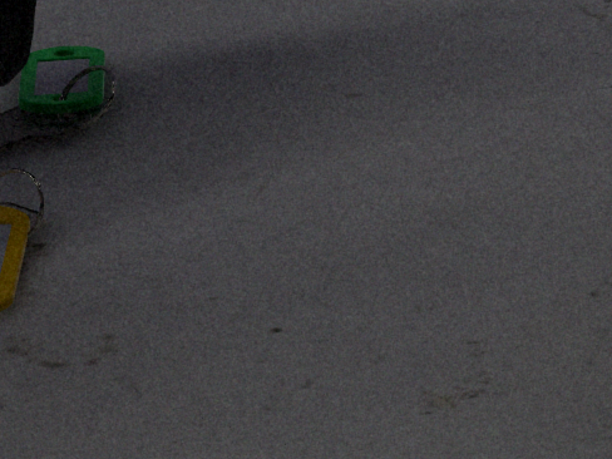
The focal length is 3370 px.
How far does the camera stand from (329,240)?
2.507ft

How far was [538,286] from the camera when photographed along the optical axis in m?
0.734

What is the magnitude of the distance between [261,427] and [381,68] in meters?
0.200

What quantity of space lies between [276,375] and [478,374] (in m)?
0.042

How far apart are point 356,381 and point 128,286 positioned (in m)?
0.074

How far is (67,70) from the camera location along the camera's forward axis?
0.865 m

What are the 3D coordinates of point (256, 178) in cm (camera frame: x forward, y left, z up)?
(80.0, 1.2, 1.2)

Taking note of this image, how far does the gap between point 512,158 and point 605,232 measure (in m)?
0.050

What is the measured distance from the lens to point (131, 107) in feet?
2.782

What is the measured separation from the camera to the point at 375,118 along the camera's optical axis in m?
0.830

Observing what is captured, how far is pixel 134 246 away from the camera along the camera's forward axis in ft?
2.520

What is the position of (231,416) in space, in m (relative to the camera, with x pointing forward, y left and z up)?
(0.686, 0.015, -0.038)

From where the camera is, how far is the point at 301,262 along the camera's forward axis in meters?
0.754

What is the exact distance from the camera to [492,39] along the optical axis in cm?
87.5

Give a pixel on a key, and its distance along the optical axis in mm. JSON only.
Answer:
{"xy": [45, 73], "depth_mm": 864}
